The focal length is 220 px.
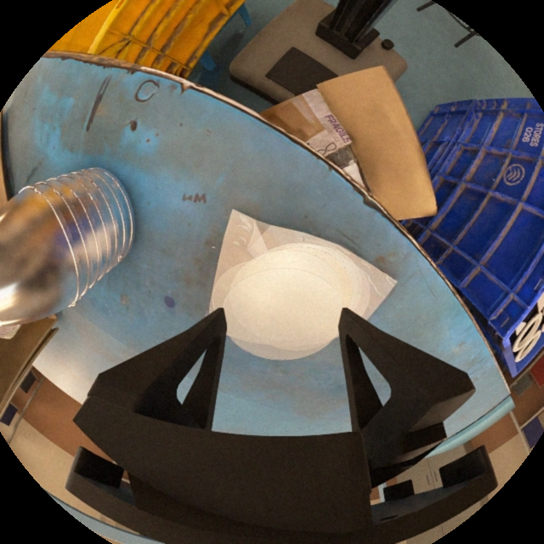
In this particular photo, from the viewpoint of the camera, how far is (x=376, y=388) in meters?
0.201

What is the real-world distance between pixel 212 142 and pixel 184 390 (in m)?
0.246

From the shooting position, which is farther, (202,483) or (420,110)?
(420,110)

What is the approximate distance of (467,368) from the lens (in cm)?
20.1

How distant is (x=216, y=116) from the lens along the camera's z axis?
0.285 ft

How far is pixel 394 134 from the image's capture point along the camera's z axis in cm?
15.9

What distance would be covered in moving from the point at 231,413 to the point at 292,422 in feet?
0.279

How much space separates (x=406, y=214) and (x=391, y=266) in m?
0.139

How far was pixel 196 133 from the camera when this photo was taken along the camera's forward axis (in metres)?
0.091

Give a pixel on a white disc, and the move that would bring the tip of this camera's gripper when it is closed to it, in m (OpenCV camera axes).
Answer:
(291, 325), offset (0.005, 0.005, 0.001)

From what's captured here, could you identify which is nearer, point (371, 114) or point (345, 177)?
point (345, 177)

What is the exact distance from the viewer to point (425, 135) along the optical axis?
23.85 inches

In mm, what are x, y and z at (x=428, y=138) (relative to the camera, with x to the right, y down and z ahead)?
(613, -520, 579)

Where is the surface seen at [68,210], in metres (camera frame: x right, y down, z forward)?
(-0.091, -0.028, 0.064)

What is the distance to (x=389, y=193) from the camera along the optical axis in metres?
0.223

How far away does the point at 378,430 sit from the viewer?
5.7cm

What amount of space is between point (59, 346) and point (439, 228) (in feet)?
2.733
